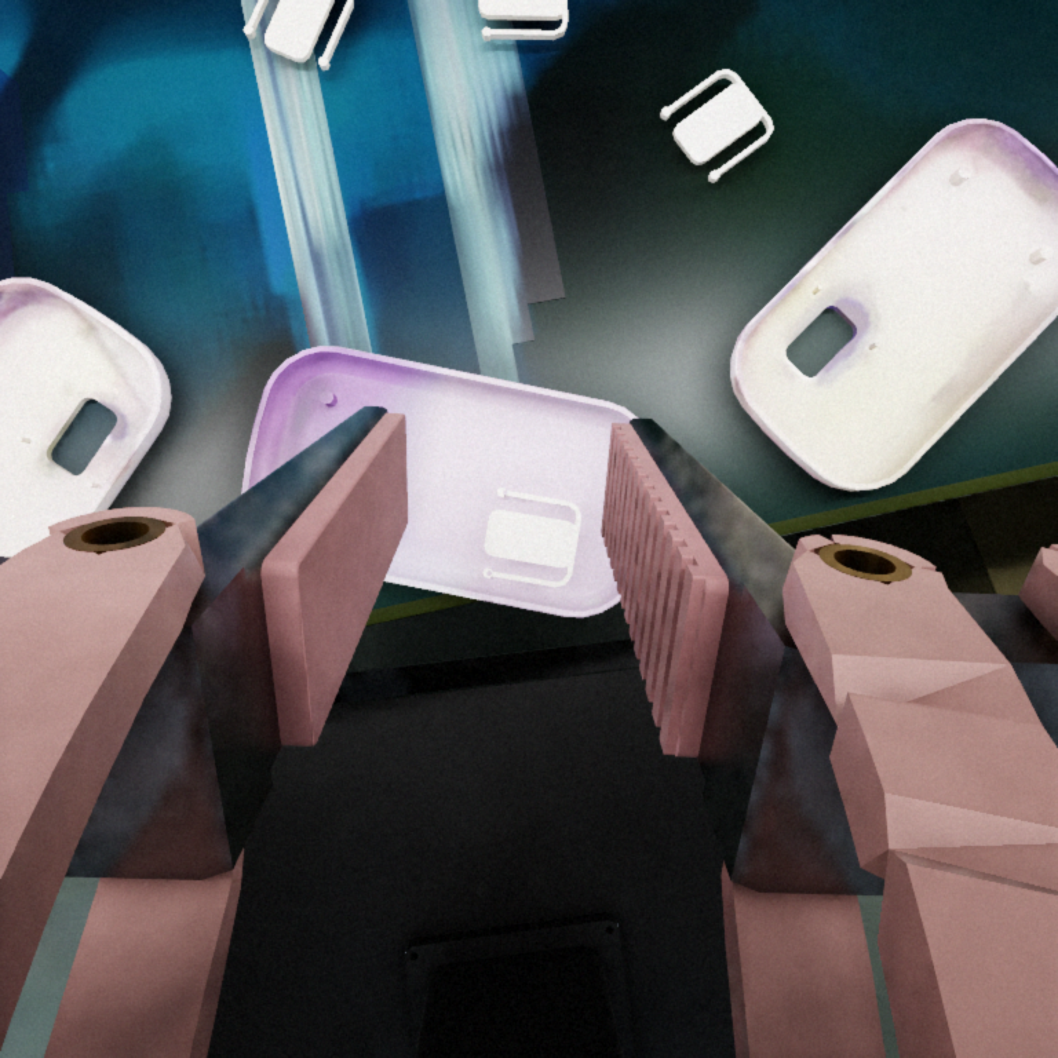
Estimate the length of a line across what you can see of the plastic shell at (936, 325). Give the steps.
Actual size ≈ 4.8 cm
Edge pixels: (840, 230), (993, 381)
Apparent size = √((993 - 840)² + (381 - 230)²) = 215 px
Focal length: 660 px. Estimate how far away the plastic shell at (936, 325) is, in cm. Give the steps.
Distance from the camera = focal length · actual size / apparent size = 660 · 4.8 / 215 = 14.7 cm
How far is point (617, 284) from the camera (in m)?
0.154
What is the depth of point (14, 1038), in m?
0.854
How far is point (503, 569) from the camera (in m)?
0.149
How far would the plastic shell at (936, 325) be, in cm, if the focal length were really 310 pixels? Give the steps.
Distance from the camera = focal length · actual size / apparent size = 310 · 4.8 / 215 = 6.9 cm
